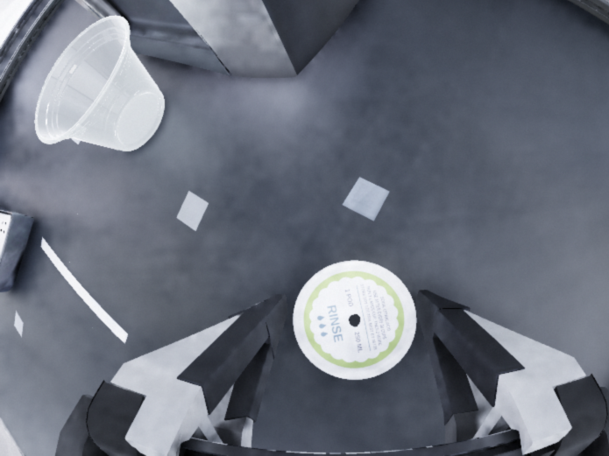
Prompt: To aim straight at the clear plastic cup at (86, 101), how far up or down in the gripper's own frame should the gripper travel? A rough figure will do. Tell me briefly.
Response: 0.10 metres up in the tool frame.

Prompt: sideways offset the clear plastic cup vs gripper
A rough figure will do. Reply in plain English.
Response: 0.20 metres left to line up with the clear plastic cup.

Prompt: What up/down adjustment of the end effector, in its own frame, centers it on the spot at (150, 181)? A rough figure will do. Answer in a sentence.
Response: The gripper's vertical error to the spot at (150, 181), expressed in its own frame, is 0.04 metres up.

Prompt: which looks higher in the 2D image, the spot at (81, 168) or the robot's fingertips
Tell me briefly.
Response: The spot at (81, 168) is higher in the 2D image.

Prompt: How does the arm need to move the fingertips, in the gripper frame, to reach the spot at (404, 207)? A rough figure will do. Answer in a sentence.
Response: You'd move 0.03 metres right, 0.03 metres up and 0.06 metres forward.

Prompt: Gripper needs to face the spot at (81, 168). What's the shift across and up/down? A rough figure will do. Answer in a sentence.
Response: Slide 0.23 metres left and 0.04 metres up.

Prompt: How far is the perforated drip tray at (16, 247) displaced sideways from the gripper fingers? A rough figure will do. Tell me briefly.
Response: For the perforated drip tray: 0.32 metres left.

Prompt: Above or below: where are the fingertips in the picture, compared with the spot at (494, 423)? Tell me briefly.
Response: The fingertips appear above the spot at (494, 423) in the picture.

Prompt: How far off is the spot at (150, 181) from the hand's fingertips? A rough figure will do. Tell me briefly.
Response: About 0.17 metres from the spot at (150, 181).

